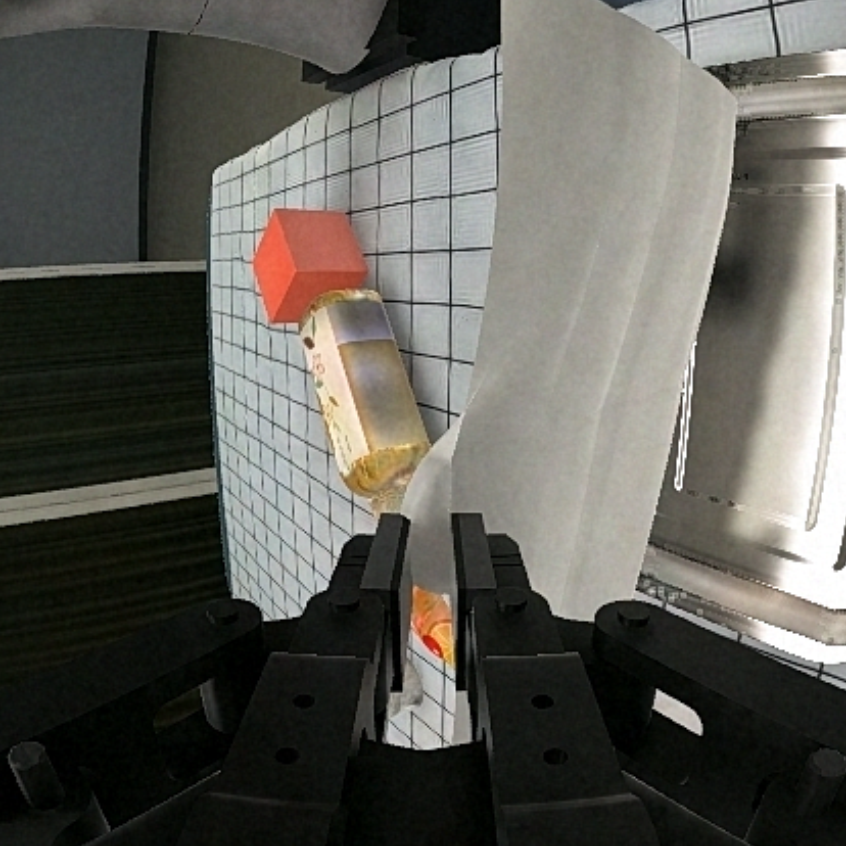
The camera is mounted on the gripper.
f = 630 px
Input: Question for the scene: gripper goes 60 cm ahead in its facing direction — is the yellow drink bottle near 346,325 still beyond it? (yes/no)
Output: No.
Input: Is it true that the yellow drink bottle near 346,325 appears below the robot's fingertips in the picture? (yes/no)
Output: No.
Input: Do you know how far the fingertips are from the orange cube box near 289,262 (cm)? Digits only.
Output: 38.9
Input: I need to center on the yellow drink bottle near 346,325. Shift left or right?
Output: left
